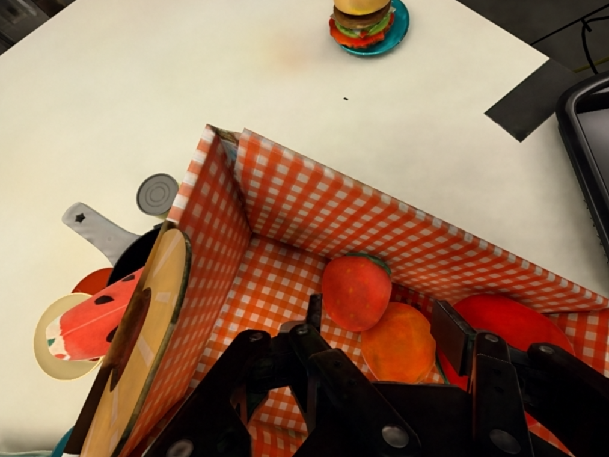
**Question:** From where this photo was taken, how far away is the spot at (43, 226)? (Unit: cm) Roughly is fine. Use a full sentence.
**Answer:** Looking through the camera, the spot at (43, 226) is about 37 centimeters away.

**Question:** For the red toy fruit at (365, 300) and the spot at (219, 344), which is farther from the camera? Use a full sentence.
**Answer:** Of the red toy fruit at (365, 300) and the spot at (219, 344), the more distant from the viewpoint is the spot at (219, 344).

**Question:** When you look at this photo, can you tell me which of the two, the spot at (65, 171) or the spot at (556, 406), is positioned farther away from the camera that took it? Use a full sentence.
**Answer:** Depth comparison of the spot at (65, 171) and the spot at (556, 406): the farther is the spot at (65, 171).

